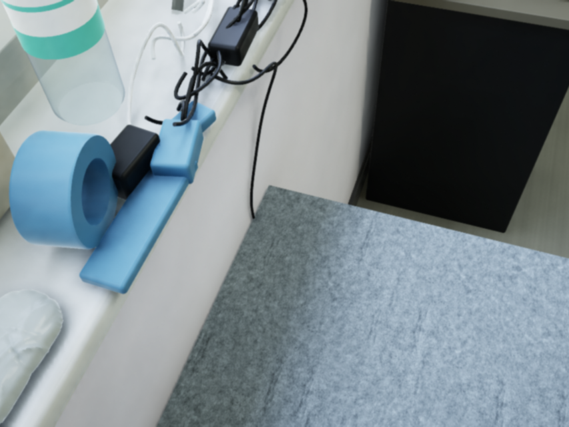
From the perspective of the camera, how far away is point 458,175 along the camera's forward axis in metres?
1.533

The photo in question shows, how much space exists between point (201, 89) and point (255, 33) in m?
0.098

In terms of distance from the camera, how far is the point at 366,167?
5.672 ft

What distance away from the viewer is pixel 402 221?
2.503ft

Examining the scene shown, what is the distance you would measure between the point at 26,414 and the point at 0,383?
2.5 centimetres

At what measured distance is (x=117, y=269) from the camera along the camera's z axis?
408 mm

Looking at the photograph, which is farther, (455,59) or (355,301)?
(455,59)

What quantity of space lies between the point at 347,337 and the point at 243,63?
0.316m

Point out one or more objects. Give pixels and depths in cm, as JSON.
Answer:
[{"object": "blue ring", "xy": [52, 185], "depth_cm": 37.4}]

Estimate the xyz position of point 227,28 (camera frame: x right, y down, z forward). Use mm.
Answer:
(-51, -166, 544)

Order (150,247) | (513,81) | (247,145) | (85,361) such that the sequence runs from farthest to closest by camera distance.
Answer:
1. (513,81)
2. (247,145)
3. (150,247)
4. (85,361)

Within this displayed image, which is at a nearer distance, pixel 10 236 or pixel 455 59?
pixel 10 236

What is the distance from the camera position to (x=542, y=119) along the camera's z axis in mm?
1315

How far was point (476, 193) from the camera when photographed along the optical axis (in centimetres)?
156.1

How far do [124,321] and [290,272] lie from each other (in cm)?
26.7

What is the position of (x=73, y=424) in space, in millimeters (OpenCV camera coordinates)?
(-157, 158, 455)

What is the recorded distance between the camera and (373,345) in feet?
2.178

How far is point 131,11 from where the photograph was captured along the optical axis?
23.75 inches
